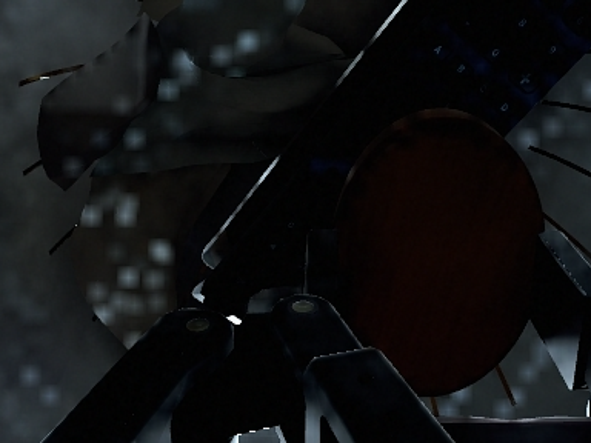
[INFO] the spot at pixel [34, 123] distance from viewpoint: 20.9 centimeters
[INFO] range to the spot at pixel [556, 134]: 26.6 centimeters
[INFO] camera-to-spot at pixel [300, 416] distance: 12.6 centimeters
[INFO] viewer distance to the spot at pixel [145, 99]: 15.1 centimeters
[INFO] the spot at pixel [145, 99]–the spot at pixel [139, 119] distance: 2.4 centimeters
